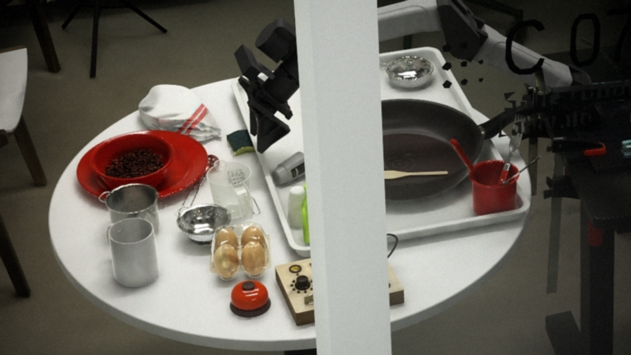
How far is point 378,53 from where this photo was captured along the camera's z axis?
147.9cm

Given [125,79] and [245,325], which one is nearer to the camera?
[245,325]

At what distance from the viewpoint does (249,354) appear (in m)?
3.995

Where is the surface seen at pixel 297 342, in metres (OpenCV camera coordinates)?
(-0.030, 0.280, 2.869)

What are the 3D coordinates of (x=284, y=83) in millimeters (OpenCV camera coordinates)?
(-59, -177, 3195)

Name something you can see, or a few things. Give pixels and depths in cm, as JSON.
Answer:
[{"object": "red bell", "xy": [248, 294], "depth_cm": 291.6}, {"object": "metal open pot", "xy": [144, 200], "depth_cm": 318.8}, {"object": "white towel", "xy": [190, 116], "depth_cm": 341.8}, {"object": "clear plastic pitcher", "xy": [226, 195], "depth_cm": 313.2}]

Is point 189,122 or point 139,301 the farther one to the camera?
point 189,122

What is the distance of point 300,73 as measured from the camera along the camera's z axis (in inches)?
62.05

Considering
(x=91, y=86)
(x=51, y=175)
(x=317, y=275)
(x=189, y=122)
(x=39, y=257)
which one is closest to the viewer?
(x=317, y=275)

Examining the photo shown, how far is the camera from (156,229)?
3.153m

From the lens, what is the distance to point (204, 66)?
203.63 inches

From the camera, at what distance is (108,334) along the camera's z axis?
408.4 cm

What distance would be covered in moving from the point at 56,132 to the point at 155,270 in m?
1.943

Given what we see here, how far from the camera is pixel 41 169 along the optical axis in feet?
15.193

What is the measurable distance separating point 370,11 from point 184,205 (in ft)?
5.931

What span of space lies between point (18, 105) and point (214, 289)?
1.401 meters

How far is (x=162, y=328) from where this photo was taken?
291.7 centimetres

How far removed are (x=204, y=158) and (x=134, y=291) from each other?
403 mm
